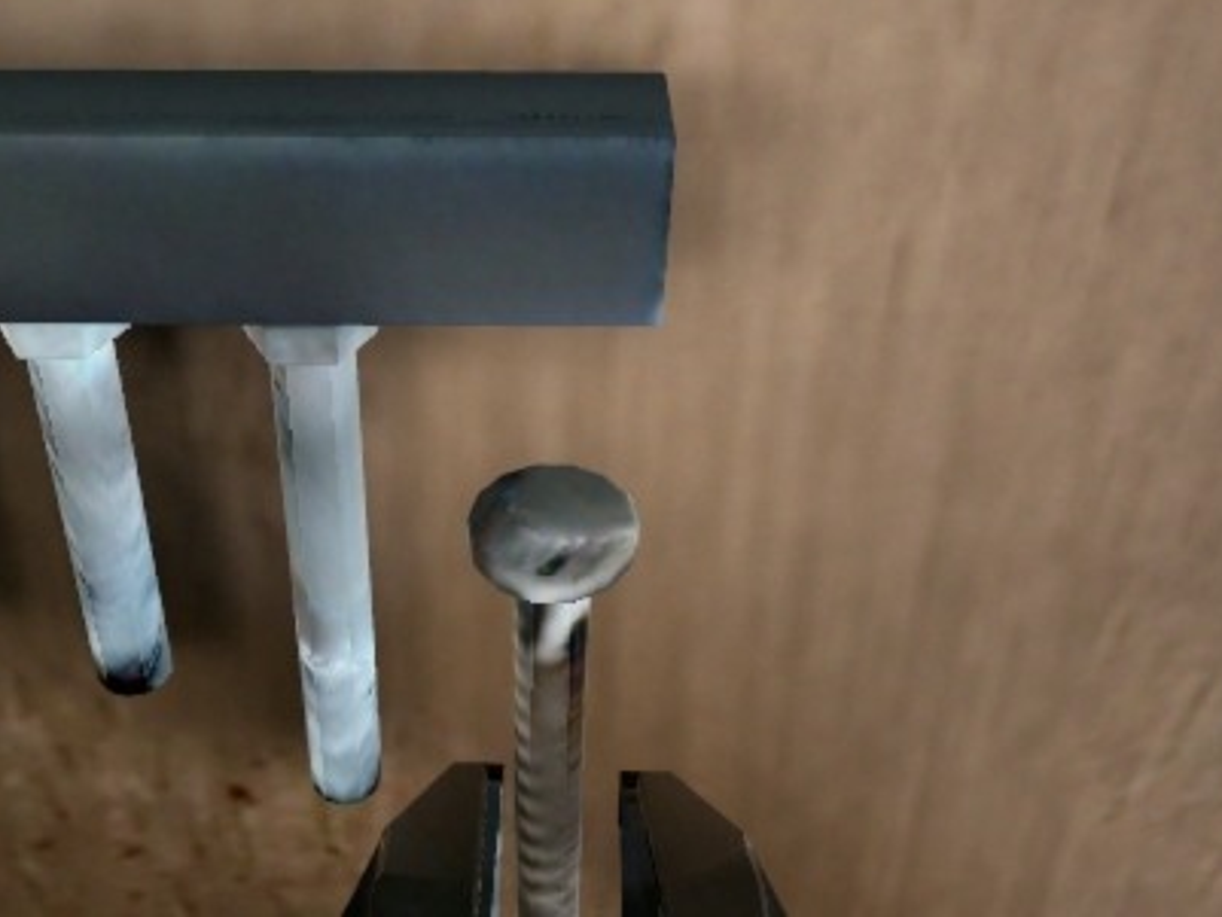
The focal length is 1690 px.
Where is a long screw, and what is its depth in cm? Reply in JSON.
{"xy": [525, 552], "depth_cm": 12.5}
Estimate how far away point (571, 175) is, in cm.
12.8
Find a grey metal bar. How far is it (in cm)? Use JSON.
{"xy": [309, 205], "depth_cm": 13.0}
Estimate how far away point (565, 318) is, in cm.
13.6
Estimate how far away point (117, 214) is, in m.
0.130
